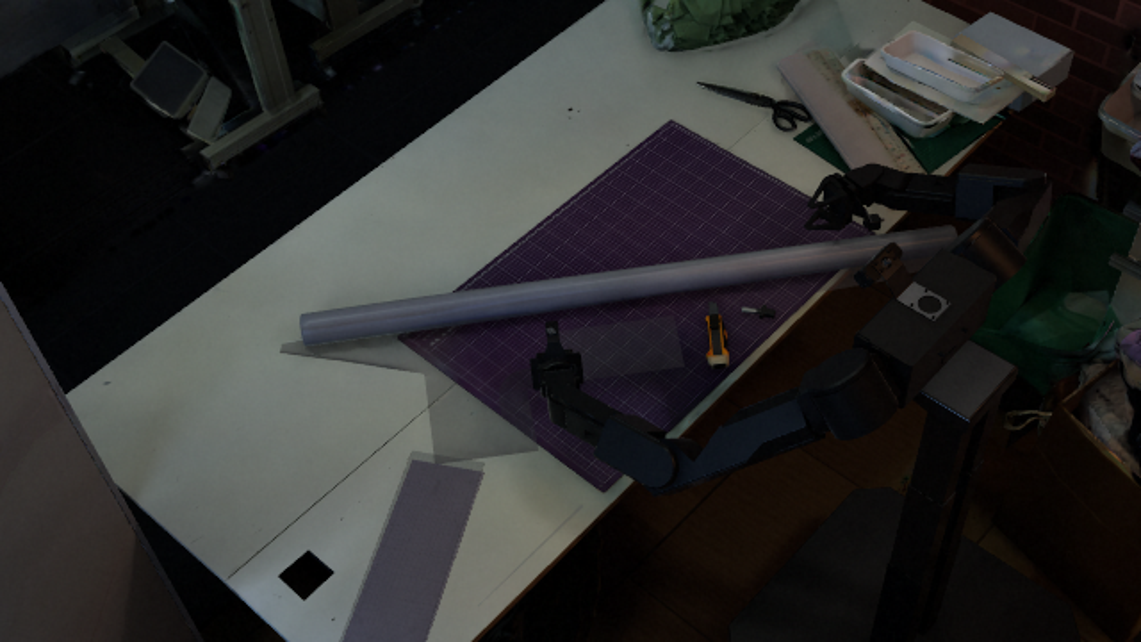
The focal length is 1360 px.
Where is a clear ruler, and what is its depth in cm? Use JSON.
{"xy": [428, 518], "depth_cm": 259.6}
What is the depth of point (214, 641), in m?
3.389
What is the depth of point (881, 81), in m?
3.274
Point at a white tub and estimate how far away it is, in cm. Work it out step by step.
Pixel: (976, 81)
Edge pixels: (887, 43), (989, 90)
Apparent size = √((989 − 887)² + (90 − 43)²) = 112 px
True size ≈ 26.0 cm
Distance = focal length × true size / apparent size = 1360 × 26.0 / 112 = 315.7 cm
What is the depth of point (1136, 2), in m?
3.362
